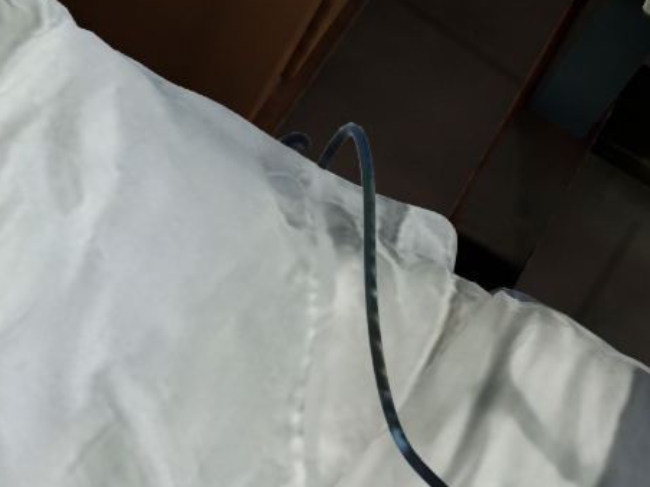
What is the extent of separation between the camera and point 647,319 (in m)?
2.204

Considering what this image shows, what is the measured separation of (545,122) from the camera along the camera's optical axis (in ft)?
6.807

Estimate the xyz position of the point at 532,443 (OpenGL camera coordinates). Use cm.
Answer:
(10.9, -10.5, -138.3)

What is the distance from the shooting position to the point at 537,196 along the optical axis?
2.048 m

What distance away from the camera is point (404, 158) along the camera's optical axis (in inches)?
86.69

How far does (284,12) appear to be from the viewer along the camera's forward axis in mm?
1849

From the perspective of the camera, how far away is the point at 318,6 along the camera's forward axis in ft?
6.283

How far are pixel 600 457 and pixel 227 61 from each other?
640 millimetres

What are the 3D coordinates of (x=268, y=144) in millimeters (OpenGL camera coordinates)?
(-31, 54, -1449)

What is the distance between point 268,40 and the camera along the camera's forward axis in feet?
6.199

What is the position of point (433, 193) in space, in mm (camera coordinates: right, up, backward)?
(90, 42, -2197)

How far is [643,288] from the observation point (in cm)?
221.4

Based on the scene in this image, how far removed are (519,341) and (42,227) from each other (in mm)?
259

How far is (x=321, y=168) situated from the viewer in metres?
1.458
